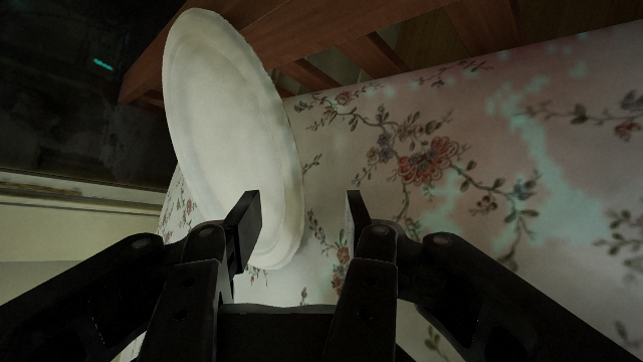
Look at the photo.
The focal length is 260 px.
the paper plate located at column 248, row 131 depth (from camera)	9.0 in.
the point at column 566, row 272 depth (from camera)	4.8 in.
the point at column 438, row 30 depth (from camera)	42.2 in.
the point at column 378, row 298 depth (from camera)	2.1 in.
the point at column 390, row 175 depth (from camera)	8.0 in.
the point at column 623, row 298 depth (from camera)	4.3 in.
